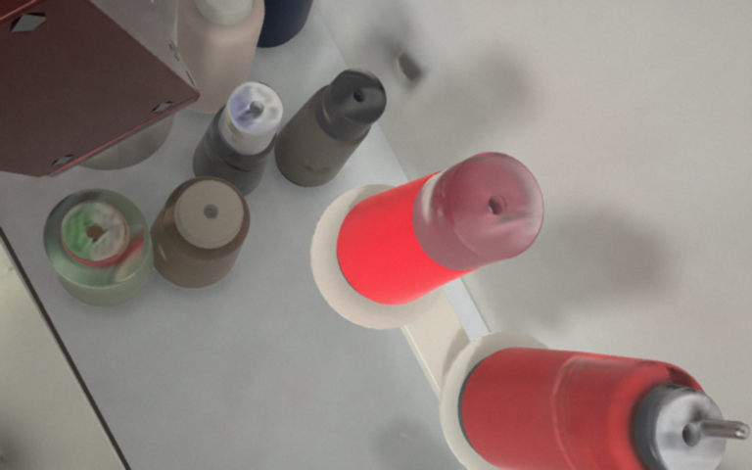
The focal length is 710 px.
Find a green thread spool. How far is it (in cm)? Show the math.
Position in the image: (98, 242)
Opposite edges: (54, 269), (147, 224)
Span in pixels = sqrt((147 - 54)**2 + (269 - 224)**2) = 103 px
True span ~ 4.7 cm
Depth = focal length * true span / span in pixels = 710 * 4.7 / 103 = 32.4 cm
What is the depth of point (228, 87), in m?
0.436
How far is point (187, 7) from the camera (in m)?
0.370
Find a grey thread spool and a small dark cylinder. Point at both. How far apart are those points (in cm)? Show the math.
Grey thread spool: pixel (245, 146), depth ~ 37.5 cm
Small dark cylinder: pixel (321, 123), depth ~ 39.7 cm
Gap across the image ~ 4.1 cm
Depth gap = 39.7 - 37.5 = 2.2 cm
Total distance = sqrt(gap across the image**2 + depth gap**2) = sqrt(4.1**2 + 2.2**2) = 4.7 cm
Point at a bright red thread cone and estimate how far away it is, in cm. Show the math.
Position in the image: (403, 244)
Opposite edges: (418, 179), (460, 276)
Span in pixels = sqrt((460 - 418)**2 + (276 - 179)**2) = 106 px
True span ~ 4.1 cm
Depth = focal length * true span / span in pixels = 710 * 4.1 / 106 = 27.5 cm
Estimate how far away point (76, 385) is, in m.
0.330
